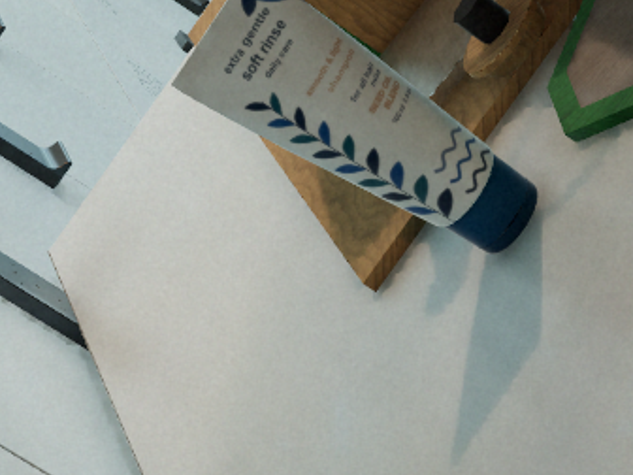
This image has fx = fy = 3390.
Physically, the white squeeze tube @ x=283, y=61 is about 0.16 m in length.
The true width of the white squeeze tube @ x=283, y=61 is 0.05 m.
